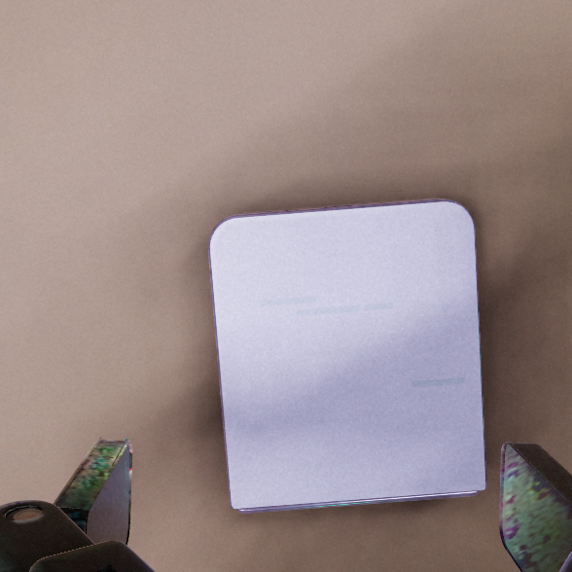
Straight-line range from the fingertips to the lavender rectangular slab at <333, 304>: 6 centimeters.
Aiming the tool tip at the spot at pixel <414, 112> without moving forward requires 3 centimeters to the right and 9 centimeters up.
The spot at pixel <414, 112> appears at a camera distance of 22 centimeters.
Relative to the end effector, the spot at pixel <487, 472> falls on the right.
